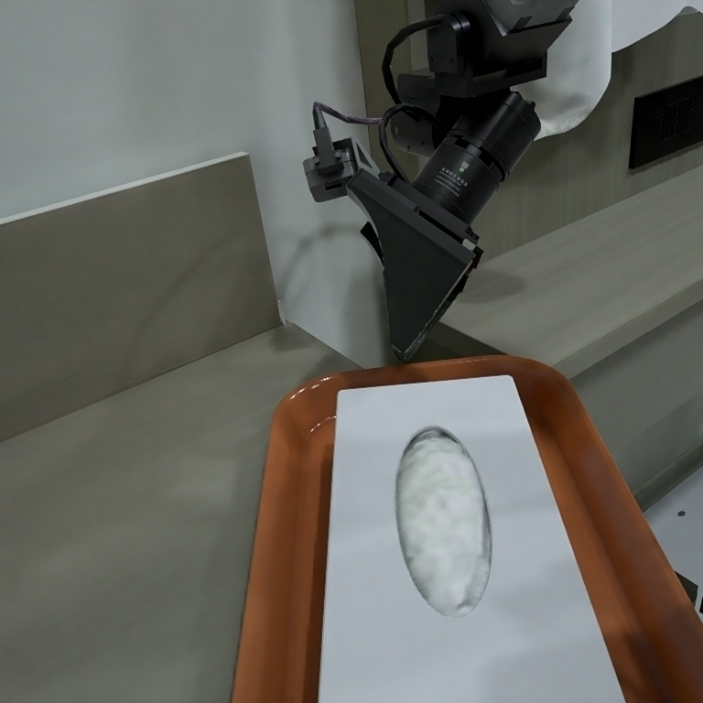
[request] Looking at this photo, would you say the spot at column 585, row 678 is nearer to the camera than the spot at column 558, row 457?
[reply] Yep.
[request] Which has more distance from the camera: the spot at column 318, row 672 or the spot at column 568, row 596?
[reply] The spot at column 318, row 672.
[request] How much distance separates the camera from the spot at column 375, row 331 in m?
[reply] 0.828 meters.
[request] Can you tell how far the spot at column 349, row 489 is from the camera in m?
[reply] 0.393 meters.
